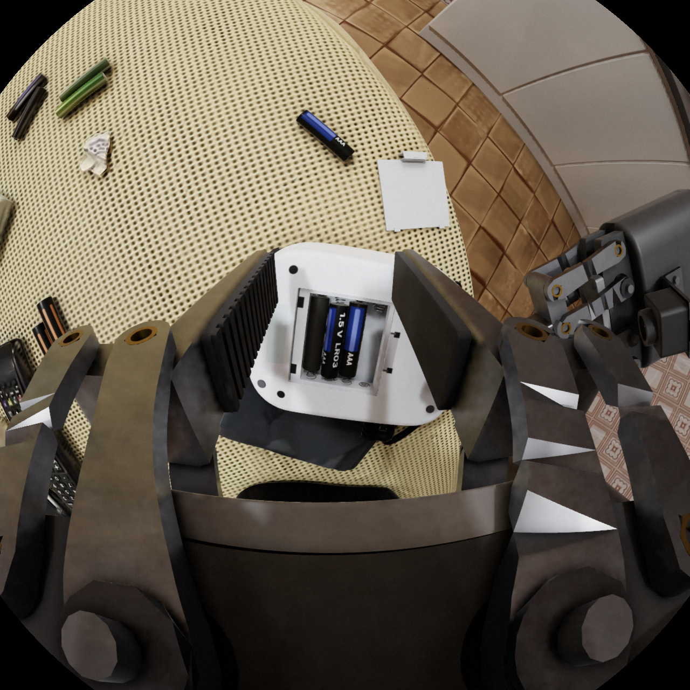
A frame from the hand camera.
<question>hey which is further back, the black blue battery located at [328, 139] or the white battery cover located at [423, 199]</question>
<answer>the white battery cover</answer>
<question>hey which is further back, pixel [430, 57] or pixel [417, 150]</question>
<answer>pixel [430, 57]</answer>
<question>hey which is further back, pixel [334, 213] or pixel [187, 227]</question>
<answer>pixel [334, 213]</answer>
<question>hey which is further back, pixel [317, 207] or pixel [566, 234]</question>
<answer>pixel [566, 234]</answer>
<question>how far the black blue battery located at [328, 139] from the white battery cover located at [423, 199]</question>
<answer>around 8.0 centimeters</answer>
<question>Depth of pixel [247, 101] from the viewer?</question>
<answer>around 13.7 centimeters</answer>
<question>Straight-line distance, pixel [334, 213] to pixel [566, 234]?</question>
<answer>around 178.9 centimeters</answer>
<question>If I drew a straight line from pixel [430, 57] to pixel [317, 207], how long would it be?</question>
<answer>around 135.2 centimeters</answer>
